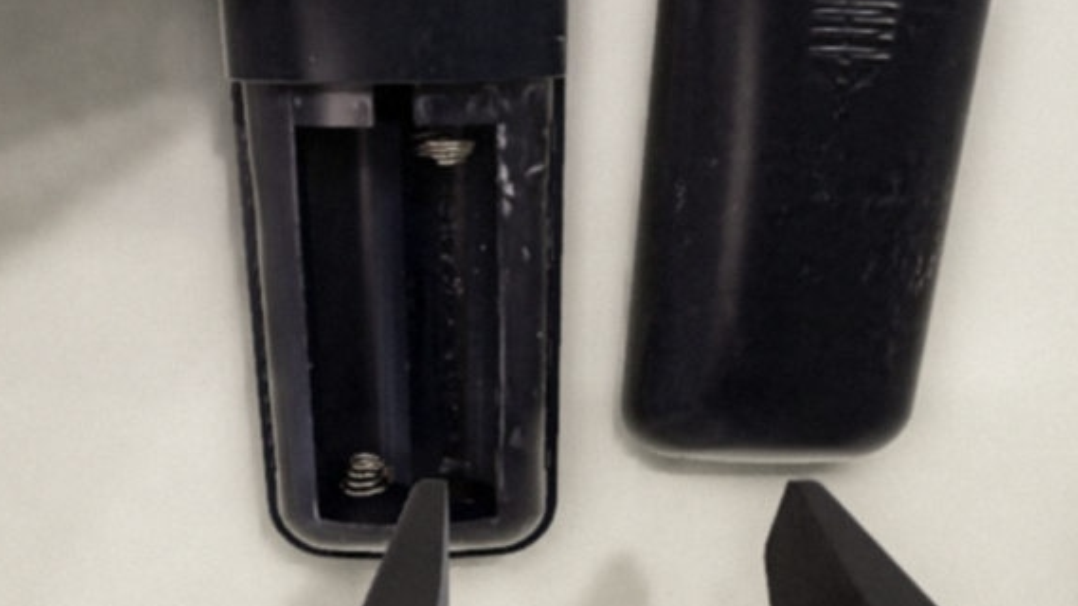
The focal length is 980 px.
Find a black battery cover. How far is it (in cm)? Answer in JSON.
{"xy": [775, 294], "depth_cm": 11.3}
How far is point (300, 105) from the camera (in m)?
0.104
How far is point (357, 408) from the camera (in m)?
0.126
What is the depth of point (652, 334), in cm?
12.0
